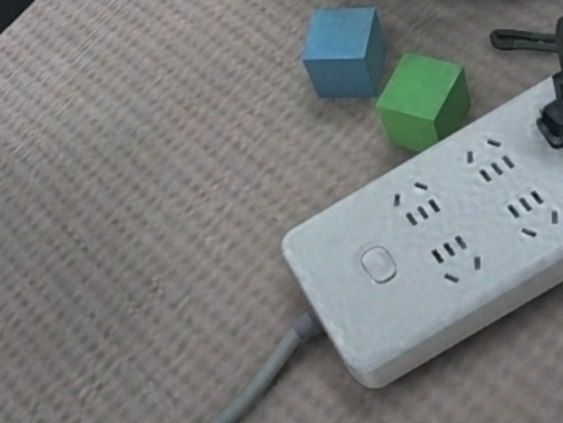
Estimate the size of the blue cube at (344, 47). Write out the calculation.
Actual span ≈ 4.9 cm
Edge pixels: (344, 8), (344, 98)
Apparent span = 98 - 8 = 90 px
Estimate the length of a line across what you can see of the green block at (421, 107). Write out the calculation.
Actual span ≈ 5.1 cm
Edge pixels: (401, 146), (447, 61)
Apparent span = √((447 - 401)² + (146 - 61)²) = 97 px
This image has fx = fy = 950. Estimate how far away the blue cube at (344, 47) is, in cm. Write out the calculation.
Depth = focal length · actual span / apparent span = 950 · 4.9 / 90 = 51.7 cm
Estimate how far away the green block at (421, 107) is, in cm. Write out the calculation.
Depth = focal length · actual span / apparent span = 950 · 5.1 / 97 = 49.9 cm
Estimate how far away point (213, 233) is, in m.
0.525
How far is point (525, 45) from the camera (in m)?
0.518
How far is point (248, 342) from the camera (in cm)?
48.7
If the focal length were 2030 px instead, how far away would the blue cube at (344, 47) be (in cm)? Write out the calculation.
Depth = focal length · actual span / apparent span = 2030 · 4.9 / 90 = 110.5 cm
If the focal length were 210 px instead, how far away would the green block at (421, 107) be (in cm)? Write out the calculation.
Depth = focal length · actual span / apparent span = 210 · 5.1 / 97 = 11.0 cm
